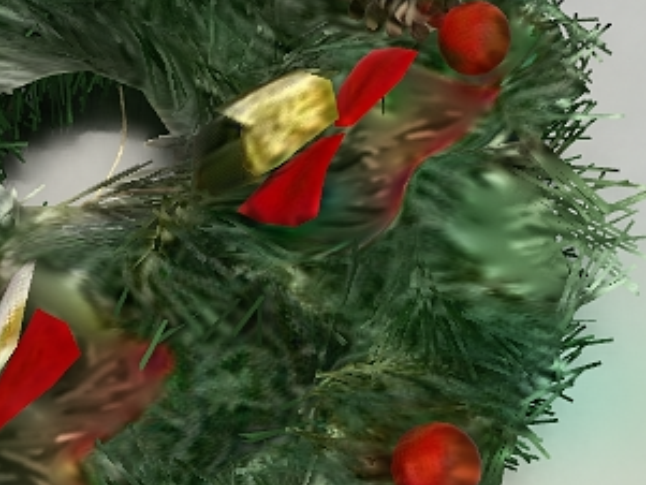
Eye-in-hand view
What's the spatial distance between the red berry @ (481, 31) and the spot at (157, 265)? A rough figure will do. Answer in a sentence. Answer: A string stretched from the red berry @ (481, 31) to the spot at (157, 265) would measure 12cm.
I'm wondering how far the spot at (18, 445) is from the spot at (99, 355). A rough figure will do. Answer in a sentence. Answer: The vector from the spot at (99, 355) to the spot at (18, 445) has a length of 3cm.
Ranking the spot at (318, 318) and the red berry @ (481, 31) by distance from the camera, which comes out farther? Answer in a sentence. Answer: Between the spot at (318, 318) and the red berry @ (481, 31), the object deeper in the scene is the red berry @ (481, 31).
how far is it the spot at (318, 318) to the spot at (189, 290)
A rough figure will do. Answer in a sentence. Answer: Taking depth into account, the spot at (318, 318) and the spot at (189, 290) are 4cm apart.
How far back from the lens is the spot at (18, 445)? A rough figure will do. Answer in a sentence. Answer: From where the picture was taken, the spot at (18, 445) is about 27cm away.
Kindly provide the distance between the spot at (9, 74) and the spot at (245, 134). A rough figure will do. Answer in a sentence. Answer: Measured in 3D, the distance from the spot at (9, 74) to the spot at (245, 134) is 8cm.
